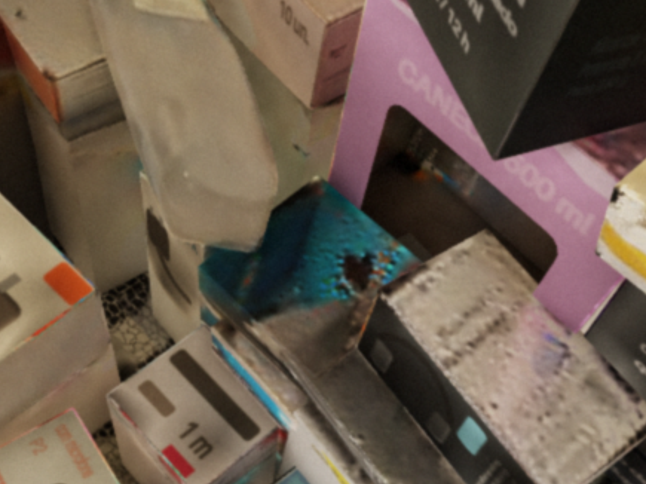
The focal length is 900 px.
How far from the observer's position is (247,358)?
47.6 cm

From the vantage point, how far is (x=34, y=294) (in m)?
0.44

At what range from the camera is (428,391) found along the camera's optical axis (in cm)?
41.3

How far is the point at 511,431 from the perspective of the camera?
38.1 centimetres

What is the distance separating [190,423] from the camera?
0.48 meters

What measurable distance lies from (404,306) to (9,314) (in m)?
0.19

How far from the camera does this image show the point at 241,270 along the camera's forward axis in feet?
1.56

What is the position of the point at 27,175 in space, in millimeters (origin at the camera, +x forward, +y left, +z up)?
(591, 192, 43)

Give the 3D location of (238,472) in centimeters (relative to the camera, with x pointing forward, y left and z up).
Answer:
(48.7, 4.6, -12.6)

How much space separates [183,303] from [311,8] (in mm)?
204

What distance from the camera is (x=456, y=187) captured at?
0.55 meters

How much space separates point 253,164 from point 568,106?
0.19 metres

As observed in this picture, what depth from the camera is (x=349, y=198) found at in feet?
1.65

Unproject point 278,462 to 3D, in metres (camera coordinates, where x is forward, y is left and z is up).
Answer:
(0.524, 0.026, -0.130)

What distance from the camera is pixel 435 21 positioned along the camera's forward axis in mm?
355
